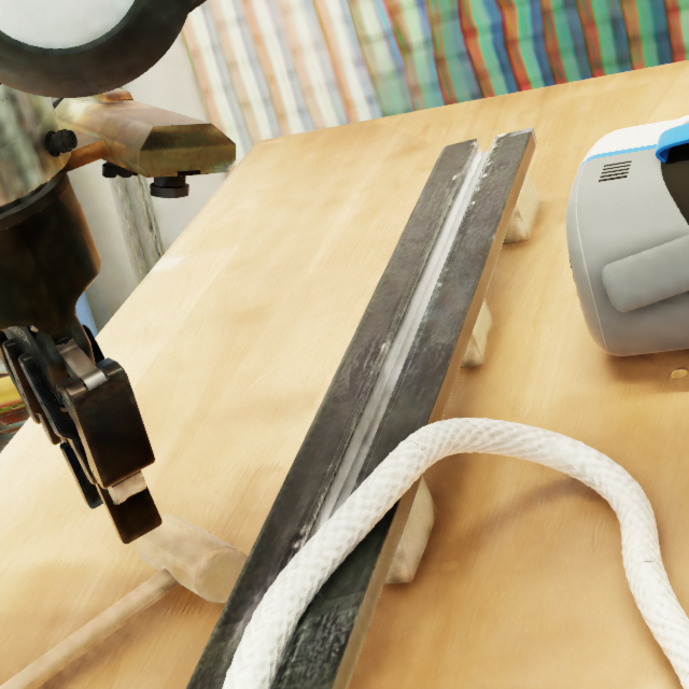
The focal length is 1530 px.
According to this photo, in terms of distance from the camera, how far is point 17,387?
0.766 m

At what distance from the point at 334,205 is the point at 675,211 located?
1.509 ft

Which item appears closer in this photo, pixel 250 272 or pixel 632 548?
pixel 632 548

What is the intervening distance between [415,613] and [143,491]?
141 millimetres

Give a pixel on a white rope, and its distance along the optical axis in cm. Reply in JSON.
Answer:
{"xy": [282, 599], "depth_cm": 63.3}

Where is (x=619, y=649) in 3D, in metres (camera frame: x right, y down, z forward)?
(0.118, 0.131, 0.655)

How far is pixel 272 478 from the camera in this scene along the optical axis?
871 millimetres

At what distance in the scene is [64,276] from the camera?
2.198 feet

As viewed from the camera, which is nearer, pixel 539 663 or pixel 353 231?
pixel 539 663

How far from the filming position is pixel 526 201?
1065 mm

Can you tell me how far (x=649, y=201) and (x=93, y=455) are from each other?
0.336 m

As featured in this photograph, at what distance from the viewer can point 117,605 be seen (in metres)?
0.768

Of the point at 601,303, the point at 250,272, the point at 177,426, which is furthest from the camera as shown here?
the point at 250,272

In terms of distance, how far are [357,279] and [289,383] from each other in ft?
0.461

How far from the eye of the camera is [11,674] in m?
0.775

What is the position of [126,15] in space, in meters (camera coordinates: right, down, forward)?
(-0.075, -0.113, 0.526)

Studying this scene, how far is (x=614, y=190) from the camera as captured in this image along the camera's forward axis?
0.840 metres

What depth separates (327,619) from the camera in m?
0.639

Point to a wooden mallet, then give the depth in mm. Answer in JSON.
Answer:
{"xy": [200, 573], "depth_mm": 759}
